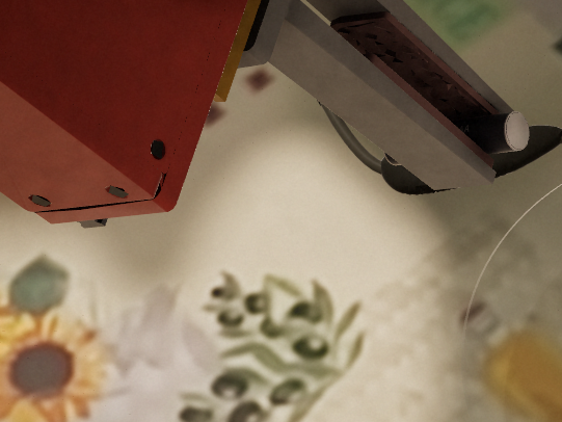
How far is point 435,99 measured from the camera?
0.656 m

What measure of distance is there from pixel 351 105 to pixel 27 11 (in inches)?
5.15

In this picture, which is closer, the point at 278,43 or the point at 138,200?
the point at 138,200

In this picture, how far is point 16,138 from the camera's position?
0.540 metres

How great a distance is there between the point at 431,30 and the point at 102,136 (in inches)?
5.17

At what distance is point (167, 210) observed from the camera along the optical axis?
0.550m

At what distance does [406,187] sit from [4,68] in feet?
0.867

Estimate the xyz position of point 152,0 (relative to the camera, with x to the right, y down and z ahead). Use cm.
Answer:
(-2.8, -4.6, 54.9)

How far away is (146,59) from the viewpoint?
21.53 inches

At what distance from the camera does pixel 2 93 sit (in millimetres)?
521

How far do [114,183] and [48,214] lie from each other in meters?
0.032

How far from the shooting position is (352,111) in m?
0.634

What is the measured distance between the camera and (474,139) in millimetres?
650

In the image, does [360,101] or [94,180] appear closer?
[94,180]

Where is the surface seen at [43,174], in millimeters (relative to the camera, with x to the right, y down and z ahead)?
(-53, -8, 552)

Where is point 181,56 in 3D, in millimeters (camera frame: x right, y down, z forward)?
(-22, -34, 555)

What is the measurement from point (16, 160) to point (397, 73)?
135 mm

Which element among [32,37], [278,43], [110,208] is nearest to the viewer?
[32,37]

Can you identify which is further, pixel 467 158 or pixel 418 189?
pixel 418 189

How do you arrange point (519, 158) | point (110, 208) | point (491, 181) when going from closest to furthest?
point (110, 208), point (491, 181), point (519, 158)

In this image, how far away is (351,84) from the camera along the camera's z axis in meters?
0.620

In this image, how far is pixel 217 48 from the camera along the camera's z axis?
22.18 inches

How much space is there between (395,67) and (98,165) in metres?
0.130
